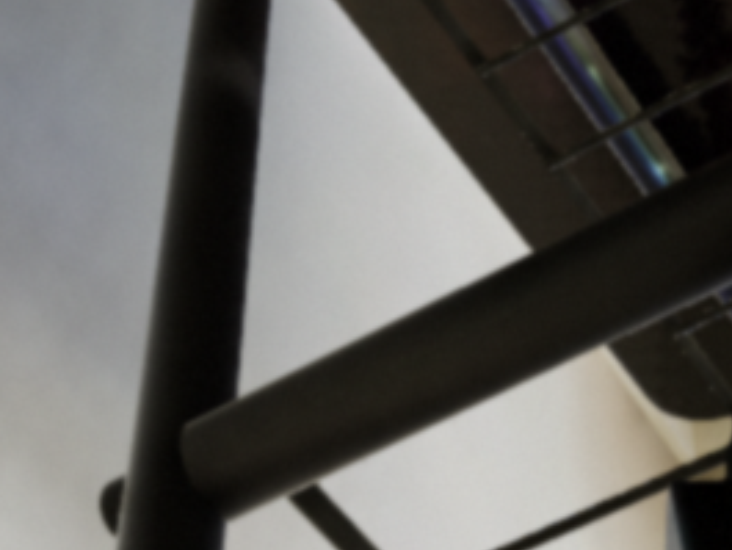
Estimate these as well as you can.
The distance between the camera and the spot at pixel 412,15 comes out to 597 millimeters.
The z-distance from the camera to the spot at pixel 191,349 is 284 millimeters.
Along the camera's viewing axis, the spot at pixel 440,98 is 617 millimeters out.
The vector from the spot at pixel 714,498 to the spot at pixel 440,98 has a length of 460 millimeters.
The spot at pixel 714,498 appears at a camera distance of 162 millimeters.
